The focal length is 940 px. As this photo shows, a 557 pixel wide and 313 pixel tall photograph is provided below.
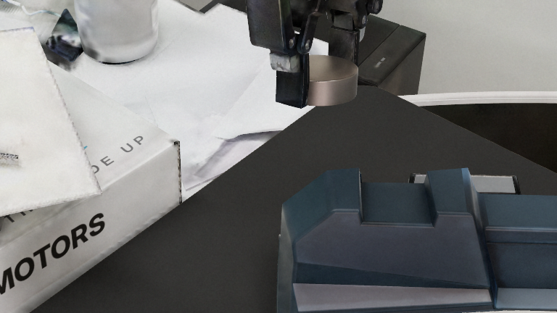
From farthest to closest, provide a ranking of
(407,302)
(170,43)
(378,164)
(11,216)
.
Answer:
(170,43) → (378,164) → (11,216) → (407,302)

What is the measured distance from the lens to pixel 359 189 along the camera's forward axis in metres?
0.589

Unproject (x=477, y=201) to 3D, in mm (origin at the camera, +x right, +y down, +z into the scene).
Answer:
(127, 29, 603)

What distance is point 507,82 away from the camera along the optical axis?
78.18 inches

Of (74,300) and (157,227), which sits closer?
(74,300)

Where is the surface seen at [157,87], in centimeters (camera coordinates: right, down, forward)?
(-16.3, -9.3, 126.0)

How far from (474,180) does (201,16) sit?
22.48 inches

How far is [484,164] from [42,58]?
0.518 metres

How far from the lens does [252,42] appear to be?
23.10 inches

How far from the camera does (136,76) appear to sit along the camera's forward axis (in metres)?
1.278

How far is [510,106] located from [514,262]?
101.4cm

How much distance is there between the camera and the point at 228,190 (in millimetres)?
1068

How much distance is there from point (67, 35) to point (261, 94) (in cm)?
30.8

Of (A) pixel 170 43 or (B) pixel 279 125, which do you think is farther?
(A) pixel 170 43

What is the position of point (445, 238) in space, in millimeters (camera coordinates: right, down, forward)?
(103, 51, 583)

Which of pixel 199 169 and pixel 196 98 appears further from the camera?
pixel 196 98

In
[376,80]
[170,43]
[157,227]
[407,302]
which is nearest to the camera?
[407,302]

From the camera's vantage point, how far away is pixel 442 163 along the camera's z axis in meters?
1.109

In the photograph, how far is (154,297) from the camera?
3.103 ft

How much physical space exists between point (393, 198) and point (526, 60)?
142.1 centimetres

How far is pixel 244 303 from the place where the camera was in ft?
3.089

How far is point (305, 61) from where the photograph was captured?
603mm

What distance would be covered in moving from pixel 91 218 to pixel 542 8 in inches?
46.97
